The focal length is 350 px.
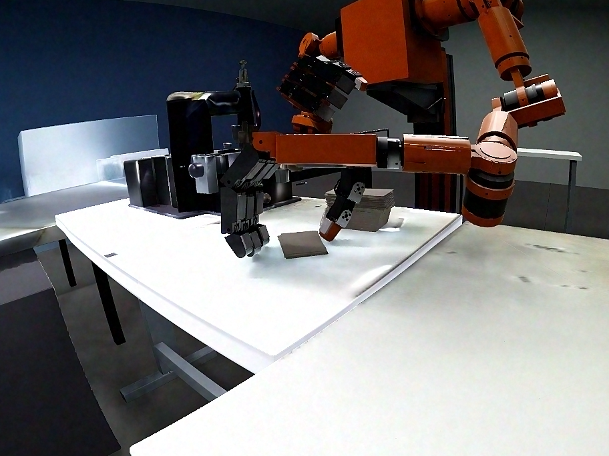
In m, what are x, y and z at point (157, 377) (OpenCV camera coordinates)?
(-0.582, 0.594, 1.221)

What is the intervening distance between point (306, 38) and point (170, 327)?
126.2 centimetres

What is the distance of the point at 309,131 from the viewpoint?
1.352m

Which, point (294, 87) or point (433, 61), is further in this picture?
point (433, 61)

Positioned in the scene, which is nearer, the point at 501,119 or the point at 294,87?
the point at 501,119

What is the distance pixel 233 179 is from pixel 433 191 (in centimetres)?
97.9

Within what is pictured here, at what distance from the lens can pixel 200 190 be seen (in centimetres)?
74.9

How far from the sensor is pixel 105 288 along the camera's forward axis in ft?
4.680

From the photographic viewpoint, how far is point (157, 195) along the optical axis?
3.088ft

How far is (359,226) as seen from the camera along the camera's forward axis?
609mm

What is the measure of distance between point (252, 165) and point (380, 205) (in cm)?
24.5

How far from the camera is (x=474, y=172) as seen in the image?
0.425 metres

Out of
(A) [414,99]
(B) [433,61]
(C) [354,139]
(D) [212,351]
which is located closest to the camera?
(C) [354,139]

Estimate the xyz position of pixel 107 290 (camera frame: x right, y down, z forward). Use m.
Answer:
(-0.913, 0.295, 1.438)

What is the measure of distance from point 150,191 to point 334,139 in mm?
710

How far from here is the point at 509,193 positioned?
1.356 ft

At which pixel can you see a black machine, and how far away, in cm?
[151,183], 93.1 cm

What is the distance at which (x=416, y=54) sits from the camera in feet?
2.867
